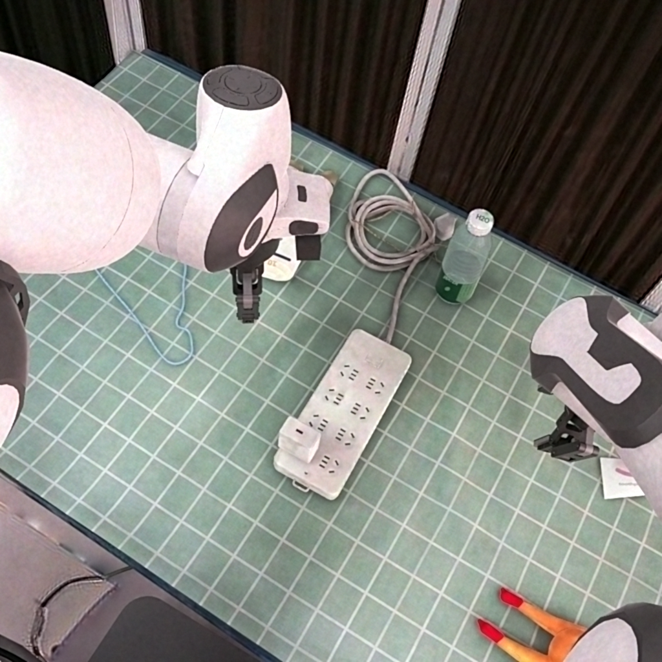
Estimate depth: the clear plastic bottle seen at (x=463, y=253).
Answer: roughly 993 mm
In this photo, does the white charger seen at (x=295, y=436) lie less than 2000 mm from the point the shot was taken from?
Answer: yes
What is the distance between the camera and the white power strip seen at (x=359, y=404)?
Answer: roughly 971 mm
Which is nearest the camera out of the spot at pixel (x=651, y=260) and the power strip cable seen at (x=400, y=290)?
Answer: the power strip cable seen at (x=400, y=290)
I need the depth offset of the yellow rubber chicken seen at (x=566, y=633) relative to the spot at pixel (x=206, y=204), please.
Answer: roughly 219 mm
Depth-wise, which is further back, the spot at pixel (x=549, y=202) or the spot at pixel (x=494, y=427)?
Answer: the spot at pixel (x=549, y=202)
please estimate depth for the spot at pixel (x=219, y=469)
Answer: roughly 942 mm
From this vantage point, how far off is the spot at pixel (x=536, y=7)?
Answer: roughly 1057 mm
